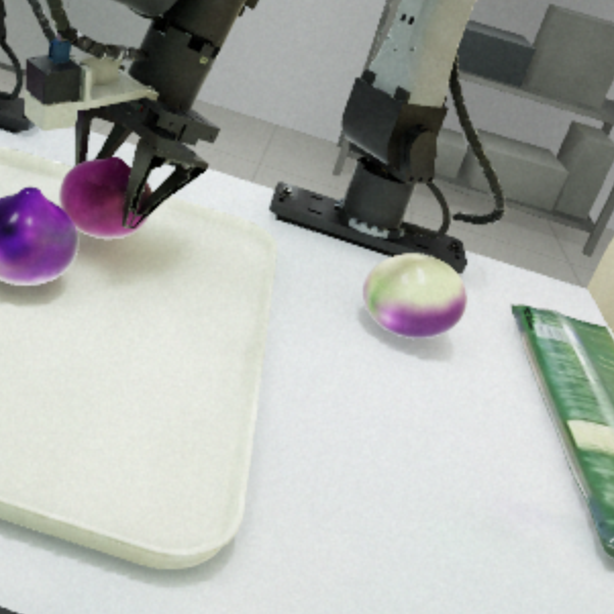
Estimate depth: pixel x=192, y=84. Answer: About 62.1 centimeters.
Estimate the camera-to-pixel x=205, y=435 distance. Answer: About 52.4 centimeters.
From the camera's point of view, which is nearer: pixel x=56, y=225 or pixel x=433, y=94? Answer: Pixel x=56, y=225.
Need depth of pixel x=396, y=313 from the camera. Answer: About 69.0 centimeters.
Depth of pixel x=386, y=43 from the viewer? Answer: About 78.1 centimeters.
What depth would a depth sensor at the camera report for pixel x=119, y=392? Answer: About 53.0 centimeters.
